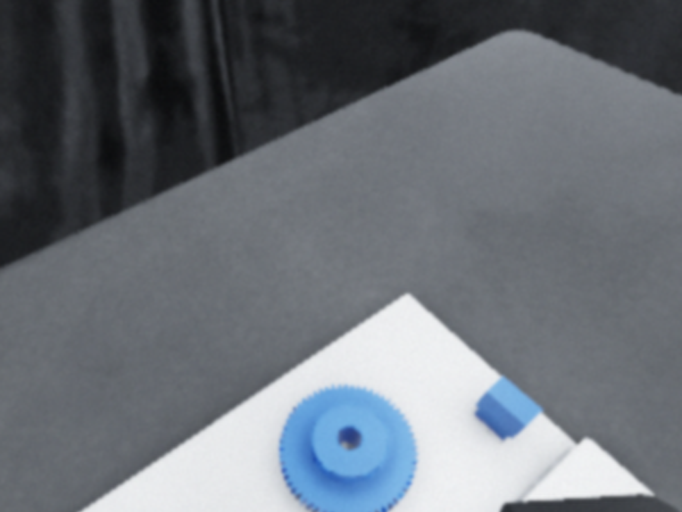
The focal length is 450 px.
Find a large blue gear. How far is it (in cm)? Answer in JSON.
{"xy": [319, 476], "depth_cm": 19.3}
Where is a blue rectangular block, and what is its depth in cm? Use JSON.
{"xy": [512, 417], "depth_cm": 19.2}
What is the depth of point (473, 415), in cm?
21.9
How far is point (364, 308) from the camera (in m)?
0.262
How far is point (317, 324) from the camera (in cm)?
25.6
